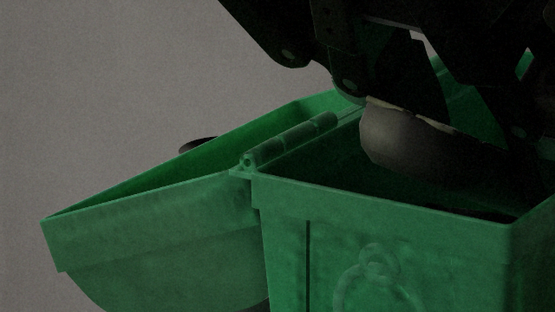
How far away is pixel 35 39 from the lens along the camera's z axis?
0.876m

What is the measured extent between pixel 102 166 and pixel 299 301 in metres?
0.395

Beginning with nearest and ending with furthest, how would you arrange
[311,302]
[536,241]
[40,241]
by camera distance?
[536,241], [311,302], [40,241]

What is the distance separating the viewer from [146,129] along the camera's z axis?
2.821 feet

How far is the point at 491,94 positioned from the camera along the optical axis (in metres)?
0.466

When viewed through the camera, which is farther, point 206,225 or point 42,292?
point 42,292

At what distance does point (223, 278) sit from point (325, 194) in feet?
0.177

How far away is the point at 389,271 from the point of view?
0.475 metres

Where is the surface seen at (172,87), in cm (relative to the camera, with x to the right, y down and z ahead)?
(-4.7, -3.1, 84.6)

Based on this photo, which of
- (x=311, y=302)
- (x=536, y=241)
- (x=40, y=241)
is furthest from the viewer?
(x=40, y=241)

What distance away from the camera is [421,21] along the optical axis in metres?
0.446

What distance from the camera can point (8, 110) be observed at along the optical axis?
896 mm

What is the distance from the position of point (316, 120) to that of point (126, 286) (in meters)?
0.073

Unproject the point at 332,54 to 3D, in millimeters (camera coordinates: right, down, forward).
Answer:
(14, -27, 491)

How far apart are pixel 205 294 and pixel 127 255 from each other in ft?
0.080

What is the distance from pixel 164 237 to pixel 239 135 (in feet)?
0.356

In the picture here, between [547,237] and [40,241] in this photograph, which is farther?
[40,241]

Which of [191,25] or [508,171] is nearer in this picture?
[508,171]

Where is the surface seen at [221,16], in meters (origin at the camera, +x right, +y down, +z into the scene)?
(-0.024, -0.061, 0.822)

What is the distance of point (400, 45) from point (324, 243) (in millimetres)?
60

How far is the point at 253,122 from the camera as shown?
0.624 meters

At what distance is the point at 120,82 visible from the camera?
2.819ft

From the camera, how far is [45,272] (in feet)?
3.001
